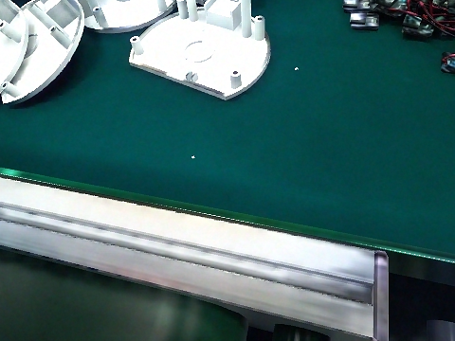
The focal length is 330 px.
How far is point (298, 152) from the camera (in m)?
0.16
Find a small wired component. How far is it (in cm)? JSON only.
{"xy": [360, 18], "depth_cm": 19.3}
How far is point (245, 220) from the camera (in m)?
0.14
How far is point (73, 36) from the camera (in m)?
0.19
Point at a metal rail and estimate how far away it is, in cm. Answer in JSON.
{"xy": [147, 240], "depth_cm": 14.8}
